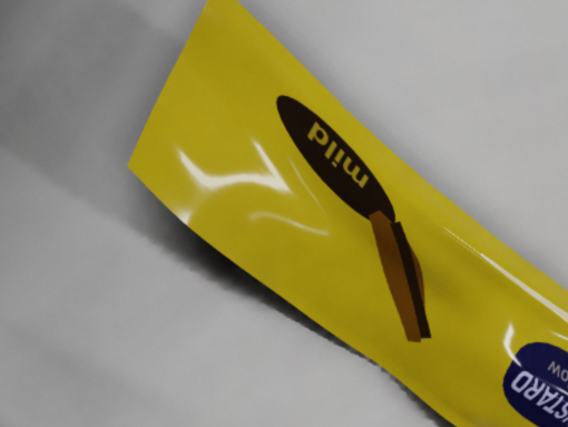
**Question:** What's the depth of pixel (197,339) in this frame? Roughly is fine.
**Answer:** 9 cm

**Question:** Where along the depth axis is pixel (146,66), counting from the camera? Roughly is fine.
**Answer:** 9 cm

**Question:** What is the distance between the camera and pixel (3,423)? Roughly is fine.
**Answer:** 10 cm

